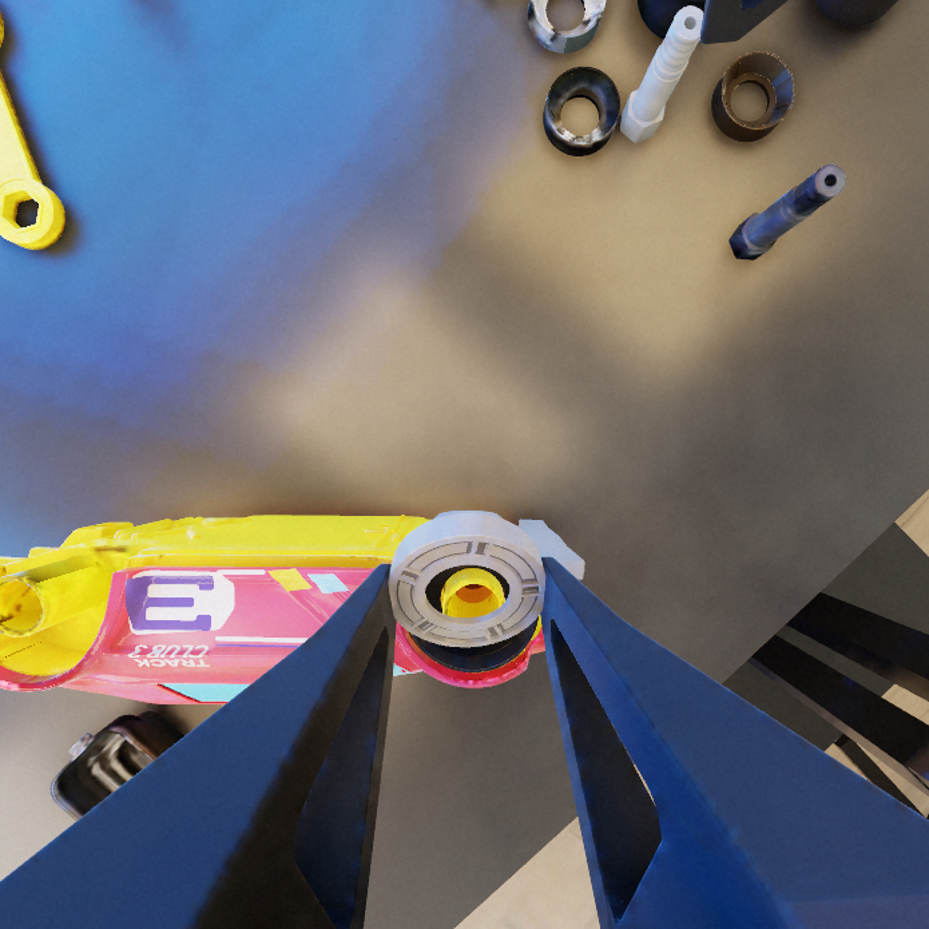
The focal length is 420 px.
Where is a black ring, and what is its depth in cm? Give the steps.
Position in the image: (563, 91)
Edge pixels: (546, 99), (616, 122)
Size in pixels = sqrt((616 - 546)^2 + (122 - 99)^2) = 74 px
Real size: about 3.8 cm
Distance from the camera = focal length * real size / size in pixels = 420 * 3.8 / 74 = 21.6 cm
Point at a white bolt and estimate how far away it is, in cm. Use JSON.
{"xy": [686, 30], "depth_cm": 17.2}
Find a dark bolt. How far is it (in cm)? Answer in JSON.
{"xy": [761, 239], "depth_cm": 21.3}
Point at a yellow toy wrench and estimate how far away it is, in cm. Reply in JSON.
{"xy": [15, 163], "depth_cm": 21.9}
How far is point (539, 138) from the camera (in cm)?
22.5
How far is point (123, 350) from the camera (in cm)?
23.0
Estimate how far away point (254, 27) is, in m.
0.220
